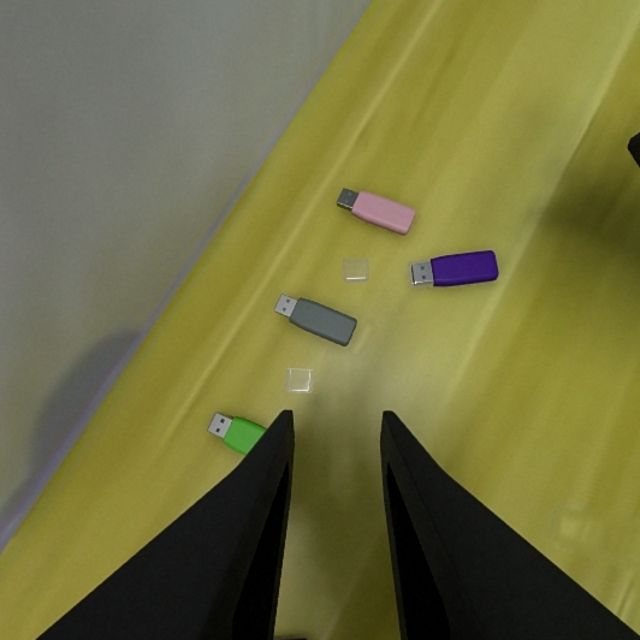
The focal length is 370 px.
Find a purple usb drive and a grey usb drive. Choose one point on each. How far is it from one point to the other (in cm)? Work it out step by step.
Purple usb drive: pixel (467, 264), depth ≈ 22.5 cm
Grey usb drive: pixel (320, 318), depth ≈ 22.2 cm
Offset across the image ≈ 9.6 cm
Depth offset = 22.5 - 22.2 = 0.3 cm
Distance = √(offset across the image² + depth offset²) = √(9.6² + 0.3²) = 9.6 cm
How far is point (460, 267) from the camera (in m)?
0.225
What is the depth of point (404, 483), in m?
0.079
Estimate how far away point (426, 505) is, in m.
0.065
